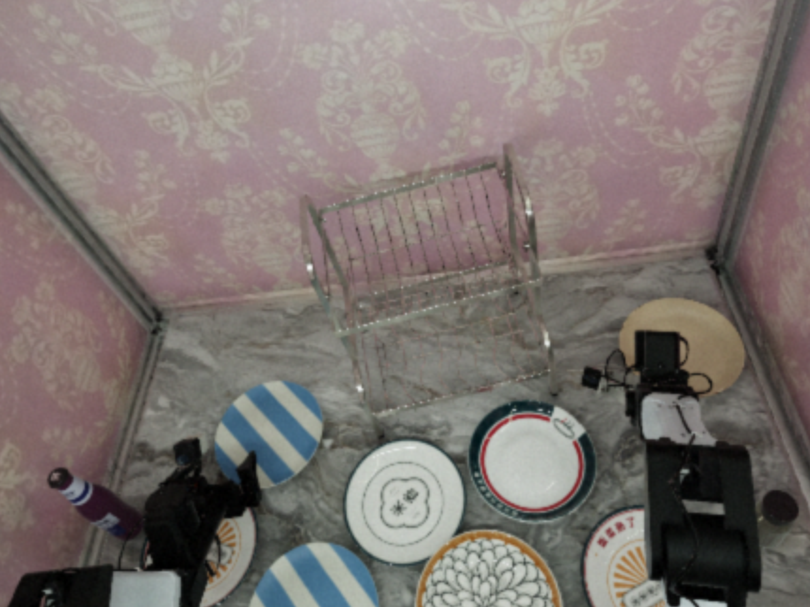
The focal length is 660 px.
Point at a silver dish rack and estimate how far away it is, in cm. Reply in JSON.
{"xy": [353, 351], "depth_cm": 106.3}
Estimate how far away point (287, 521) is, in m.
1.084
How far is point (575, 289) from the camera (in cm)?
126.5
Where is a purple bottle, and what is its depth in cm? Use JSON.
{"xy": [91, 506], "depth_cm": 101.3}
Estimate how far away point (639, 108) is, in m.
1.041
